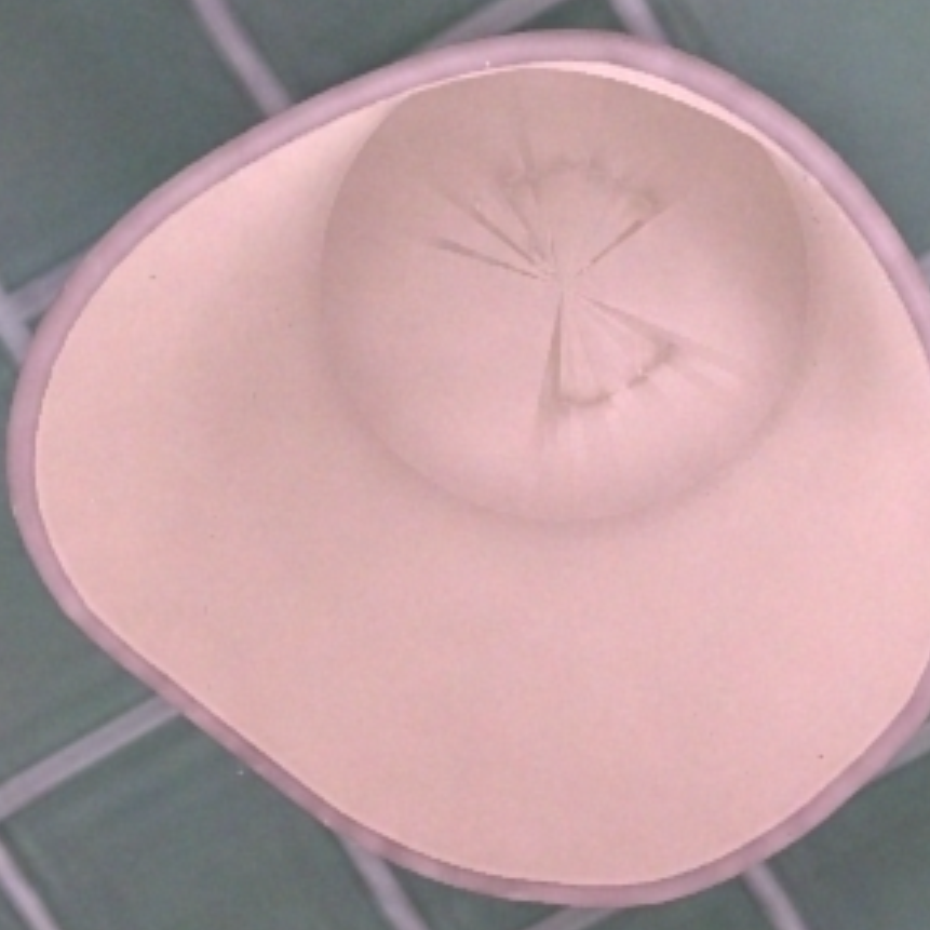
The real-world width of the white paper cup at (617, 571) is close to 7.2 centimetres.
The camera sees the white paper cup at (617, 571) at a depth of 25.4 centimetres.
